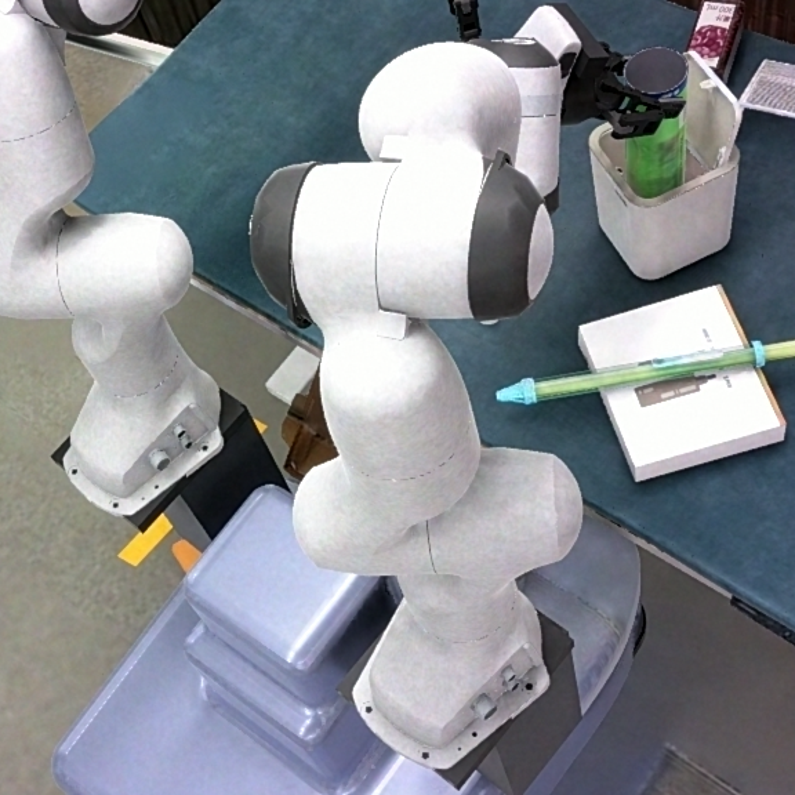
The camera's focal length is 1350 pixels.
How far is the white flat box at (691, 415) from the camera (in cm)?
147.7
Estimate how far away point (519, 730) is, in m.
1.552
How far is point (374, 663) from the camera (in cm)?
144.3
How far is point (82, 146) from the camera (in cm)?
135.2
